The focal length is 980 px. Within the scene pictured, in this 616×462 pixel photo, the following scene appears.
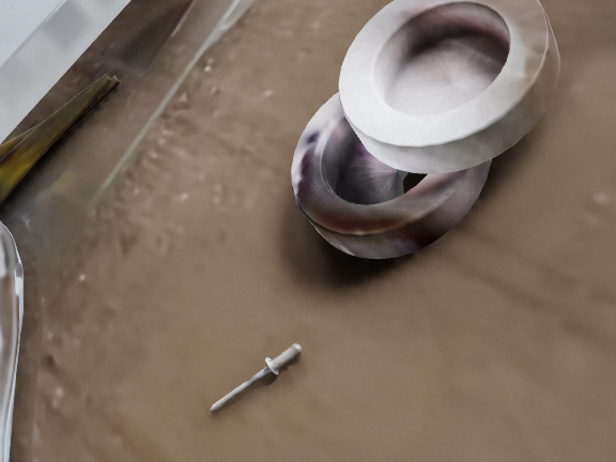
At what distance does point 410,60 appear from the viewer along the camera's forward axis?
315 mm

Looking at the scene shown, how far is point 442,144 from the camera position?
27.5 cm

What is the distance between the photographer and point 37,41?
37.8 centimetres

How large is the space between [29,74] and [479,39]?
0.178 metres

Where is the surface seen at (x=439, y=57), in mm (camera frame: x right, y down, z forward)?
(42, -55, 311)

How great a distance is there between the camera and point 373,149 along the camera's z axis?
0.293 meters

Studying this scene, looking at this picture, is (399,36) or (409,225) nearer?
(409,225)

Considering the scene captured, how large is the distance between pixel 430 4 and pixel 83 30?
0.502 feet

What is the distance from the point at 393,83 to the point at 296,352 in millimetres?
91

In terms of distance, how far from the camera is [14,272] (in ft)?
1.247

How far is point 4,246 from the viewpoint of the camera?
390 mm

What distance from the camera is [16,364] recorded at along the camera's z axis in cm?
35.6

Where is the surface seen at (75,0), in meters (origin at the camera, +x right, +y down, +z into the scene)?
(-0.091, -0.090, 0.382)

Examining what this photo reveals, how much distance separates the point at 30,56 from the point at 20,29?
0.013 m

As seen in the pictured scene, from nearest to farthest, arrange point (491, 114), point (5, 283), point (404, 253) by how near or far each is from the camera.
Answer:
point (491, 114) < point (404, 253) < point (5, 283)

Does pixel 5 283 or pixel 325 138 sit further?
pixel 5 283

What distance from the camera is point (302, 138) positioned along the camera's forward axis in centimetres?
32.2
